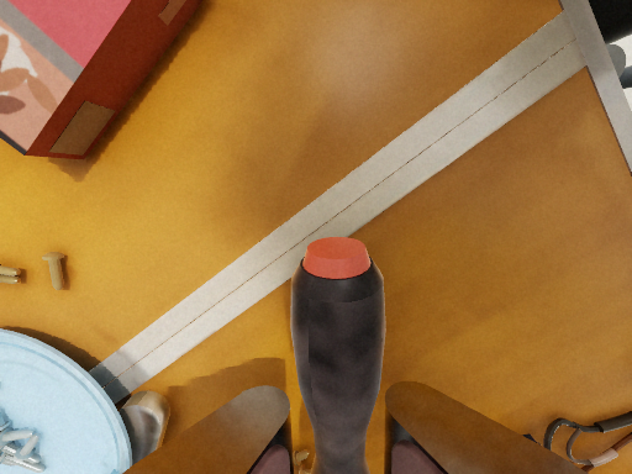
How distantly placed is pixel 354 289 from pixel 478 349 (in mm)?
117

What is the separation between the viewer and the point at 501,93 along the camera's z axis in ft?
0.32

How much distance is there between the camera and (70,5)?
0.07 meters

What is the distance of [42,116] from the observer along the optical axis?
7.7cm

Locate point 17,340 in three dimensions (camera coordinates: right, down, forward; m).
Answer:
(-0.135, 0.047, 0.110)

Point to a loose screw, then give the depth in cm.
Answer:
[49,257], 10.5 cm

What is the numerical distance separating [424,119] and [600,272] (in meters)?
0.12

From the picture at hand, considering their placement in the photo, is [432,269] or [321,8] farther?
[432,269]

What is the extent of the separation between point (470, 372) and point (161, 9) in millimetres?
204

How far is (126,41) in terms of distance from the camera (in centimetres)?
7.8

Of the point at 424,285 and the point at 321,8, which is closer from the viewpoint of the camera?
the point at 321,8

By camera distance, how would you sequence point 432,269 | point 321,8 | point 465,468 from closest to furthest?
point 465,468 → point 321,8 → point 432,269

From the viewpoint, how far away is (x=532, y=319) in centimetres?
12.3

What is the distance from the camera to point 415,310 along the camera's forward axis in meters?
0.12

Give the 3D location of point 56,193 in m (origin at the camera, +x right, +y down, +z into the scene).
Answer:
(-0.112, -0.019, 0.105)

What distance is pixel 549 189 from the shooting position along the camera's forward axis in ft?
0.35

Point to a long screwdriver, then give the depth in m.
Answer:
(342, 335), 0.053 m

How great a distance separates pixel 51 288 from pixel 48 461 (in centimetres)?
9.8

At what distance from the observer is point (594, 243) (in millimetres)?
114
